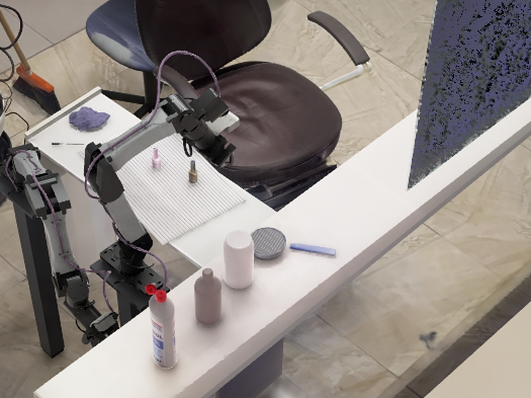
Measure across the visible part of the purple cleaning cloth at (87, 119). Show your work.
Real span ≈ 10.6 cm
Endpoints: (70, 114), (102, 124)
Apparent span = √((102 − 70)² + (124 − 114)²) = 34 px
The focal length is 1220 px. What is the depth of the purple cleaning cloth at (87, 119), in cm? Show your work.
Depth = focal length × real span ÷ apparent span = 1220 × 10.6 ÷ 34 = 380.4 cm
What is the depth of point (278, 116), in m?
3.917
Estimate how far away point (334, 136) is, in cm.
389.1
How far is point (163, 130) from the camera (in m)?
2.949
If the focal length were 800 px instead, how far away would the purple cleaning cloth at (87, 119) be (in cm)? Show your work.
Depth = focal length × real span ÷ apparent span = 800 × 10.6 ÷ 34 = 249.4 cm
